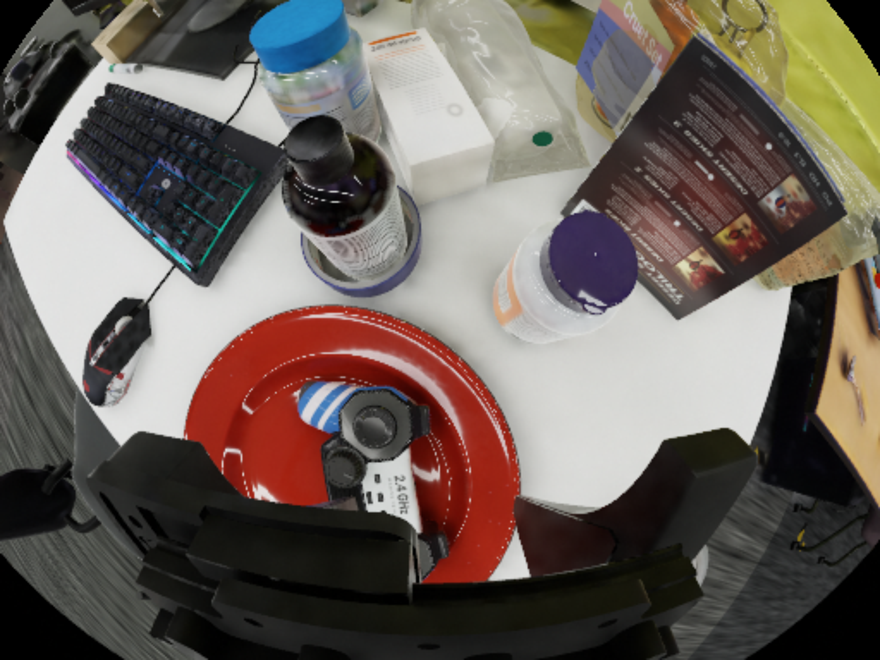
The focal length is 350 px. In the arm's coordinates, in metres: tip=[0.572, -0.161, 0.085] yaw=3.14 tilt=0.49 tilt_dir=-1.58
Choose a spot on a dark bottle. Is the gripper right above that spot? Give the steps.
Dark bottle: at (360, 251)
Where the gripper would land: (435, 458)
Offset right in the image ≈ -0.041 m
Offset up in the image ≈ 0.129 m
Image right, in the arm's axes = (cos(yaw), sin(yaw)) = (cos(3.14), sin(3.14)) = (-1.000, 0.002)
Image up, in the arm's axes = (-sin(yaw), cos(yaw)) = (-0.002, -1.000)
Move = offset right × image right + offset up × image up = -0.041 × (-1.000, 0.002) + 0.129 × (-0.002, -1.000) = (0.041, -0.129) m
Target = tip + move = (0.572, -0.161) + (0.041, -0.129) = (0.613, -0.290) m
Length of the move = √(0.041² + (-0.129)²) = 0.135 m
Lined up (within 0.02 m)? 0.135 ≥ 0.02, so no
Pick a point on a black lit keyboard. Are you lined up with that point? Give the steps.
Black lit keyboard: at (184, 165)
Where the gripper would land: (435, 458)
Offset right in the image ≈ -0.227 m
Offset up in the image ≈ 0.241 m
Image right, in the arm's axes = (cos(yaw), sin(yaw)) = (cos(3.14), sin(3.14)) = (-1.000, 0.002)
Image up, in the arm's axes = (-sin(yaw), cos(yaw)) = (-0.002, -1.000)
Move = offset right × image right + offset up × image up = -0.227 × (-1.000, 0.002) + 0.241 × (-0.002, -1.000) = (0.227, -0.241) m
Target = tip + move = (0.572, -0.161) + (0.227, -0.241) = (0.799, -0.402) m
Length of the move = √(0.227² + (-0.241)²) = 0.331 m
Lined up (within 0.02 m)? 0.331 ≥ 0.02, so no
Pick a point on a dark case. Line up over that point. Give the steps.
Dark case: at (750, 172)
Where the gripper would land: (435, 458)
Offset right in the image ≈ 0.186 m
Offset up in the image ≈ 0.170 m
Image right, in the arm's axes = (cos(yaw), sin(yaw)) = (cos(3.14), sin(3.14)) = (-1.000, 0.002)
Image up, in the arm's axes = (-sin(yaw), cos(yaw)) = (-0.002, -1.000)
Move = offset right × image right + offset up × image up = 0.186 × (-1.000, 0.002) + 0.170 × (-0.002, -1.000) = (-0.186, -0.170) m
Target = tip + move = (0.572, -0.161) + (-0.186, -0.170) = (0.386, -0.331) m
Length of the move = √((-0.186)² + (-0.170)²) = 0.252 m
Already lined up (within 0.02 m)? 0.252 ≥ 0.02, so no
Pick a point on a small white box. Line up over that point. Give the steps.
Small white box: at (433, 157)
Where the gripper would land: (435, 458)
Offset right in the image ≈ 0.000 m
Offset up in the image ≈ 0.195 m
Image right, in the arm's axes = (cos(yaw), sin(yaw)) = (cos(3.14), sin(3.14)) = (-1.000, 0.002)
Image up, in the arm's axes = (-sin(yaw), cos(yaw)) = (-0.002, -1.000)
Move = offset right × image right + offset up × image up = 0.000 × (-1.000, 0.002) + 0.195 × (-0.002, -1.000) = (0.000, -0.195) m
Target = tip + move = (0.572, -0.161) + (0.000, -0.195) = (0.572, -0.356) m
Length of the move = √(0.000² + (-0.195)²) = 0.195 m
Already lined up (within 0.02 m)? 0.195 ≥ 0.02, so no
